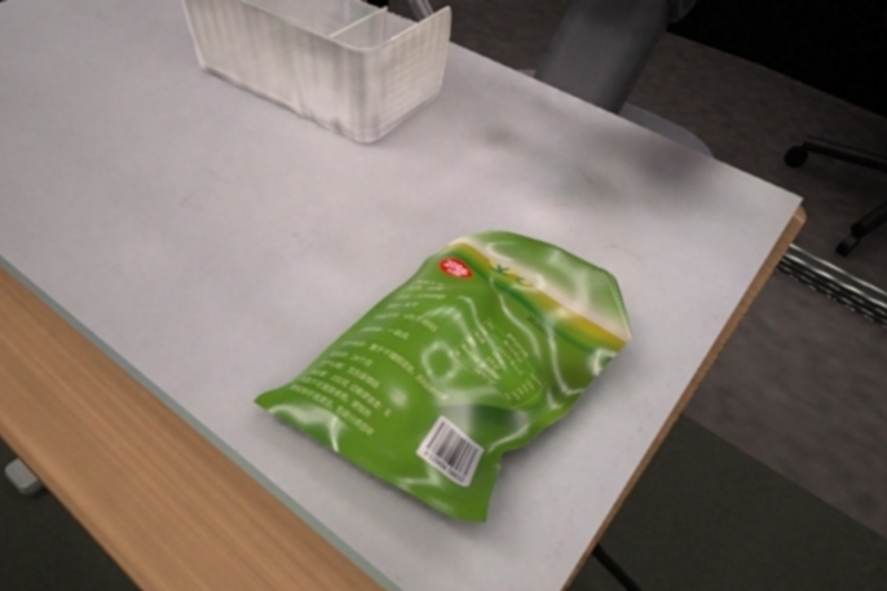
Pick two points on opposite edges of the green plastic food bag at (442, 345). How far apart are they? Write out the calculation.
Actual size ≈ 13.3 cm
Edges: (383, 298), (545, 427)
Size in the image = √((545 − 383)² + (427 − 298)²) = 207 px
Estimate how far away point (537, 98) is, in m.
0.660
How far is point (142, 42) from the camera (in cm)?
66.3
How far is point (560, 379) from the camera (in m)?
0.404
